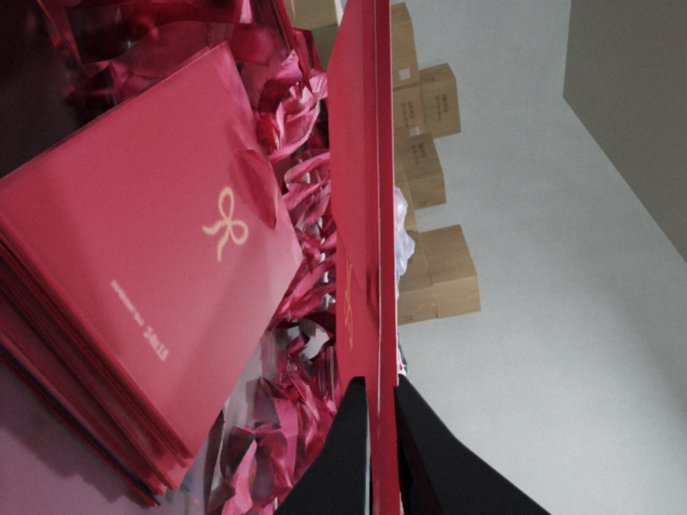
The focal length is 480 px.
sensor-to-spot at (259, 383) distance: 15.8 inches
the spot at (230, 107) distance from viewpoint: 9.9 inches
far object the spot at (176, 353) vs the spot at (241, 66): the spot at (241, 66)
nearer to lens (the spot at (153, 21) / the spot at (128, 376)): the spot at (128, 376)
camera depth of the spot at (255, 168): 10.2 inches
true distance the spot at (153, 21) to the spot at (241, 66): 2.4 inches
